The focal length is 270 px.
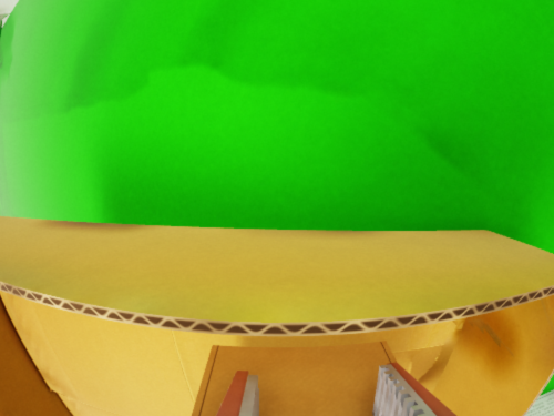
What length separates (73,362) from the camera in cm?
14.0

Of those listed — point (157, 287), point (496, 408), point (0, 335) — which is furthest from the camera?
point (0, 335)

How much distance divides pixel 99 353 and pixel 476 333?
237 mm

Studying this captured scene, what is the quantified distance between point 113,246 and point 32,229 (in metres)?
0.067

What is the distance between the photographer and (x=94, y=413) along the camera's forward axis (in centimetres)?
16.2

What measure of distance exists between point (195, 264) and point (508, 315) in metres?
0.147

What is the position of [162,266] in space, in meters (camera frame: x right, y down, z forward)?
(-0.034, 0.017, 0.074)

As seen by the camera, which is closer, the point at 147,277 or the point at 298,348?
the point at 147,277

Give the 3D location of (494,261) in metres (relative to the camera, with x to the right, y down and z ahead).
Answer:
(0.077, 0.019, 0.073)

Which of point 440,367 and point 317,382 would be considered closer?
point 317,382

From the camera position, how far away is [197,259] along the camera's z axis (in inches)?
3.24

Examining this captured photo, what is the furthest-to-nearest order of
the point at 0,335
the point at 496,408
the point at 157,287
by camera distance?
the point at 0,335 > the point at 496,408 > the point at 157,287

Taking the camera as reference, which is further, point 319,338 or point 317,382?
point 319,338

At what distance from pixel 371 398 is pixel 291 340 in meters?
0.060

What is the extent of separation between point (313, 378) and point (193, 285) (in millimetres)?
62

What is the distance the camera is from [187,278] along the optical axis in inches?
2.65

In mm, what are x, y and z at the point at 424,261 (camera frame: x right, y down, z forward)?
(48, 17, 79)

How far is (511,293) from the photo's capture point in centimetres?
4.9

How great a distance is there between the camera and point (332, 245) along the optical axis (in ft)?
0.323

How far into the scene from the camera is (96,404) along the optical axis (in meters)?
0.154

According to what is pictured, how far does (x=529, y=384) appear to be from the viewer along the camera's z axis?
6.8 cm

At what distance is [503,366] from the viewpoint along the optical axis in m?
0.089

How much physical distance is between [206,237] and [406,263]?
2.92 inches
